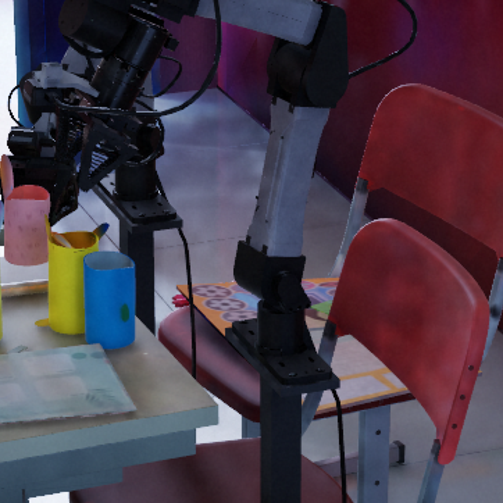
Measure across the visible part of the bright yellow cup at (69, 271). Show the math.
True size ≈ 13.9 cm
Opposite edges: (61, 333), (75, 230)
Apparent size = √((75 − 61)² + (333 − 230)²) = 104 px
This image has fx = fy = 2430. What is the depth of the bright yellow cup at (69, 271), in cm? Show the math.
Depth = focal length × true size ÷ apparent size = 2430 × 13.9 ÷ 104 = 324.8 cm
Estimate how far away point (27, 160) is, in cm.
335.6
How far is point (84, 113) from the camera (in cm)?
286.1
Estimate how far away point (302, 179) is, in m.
3.047
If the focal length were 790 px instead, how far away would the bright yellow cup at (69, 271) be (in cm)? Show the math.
Depth = focal length × true size ÷ apparent size = 790 × 13.9 ÷ 104 = 105.6 cm
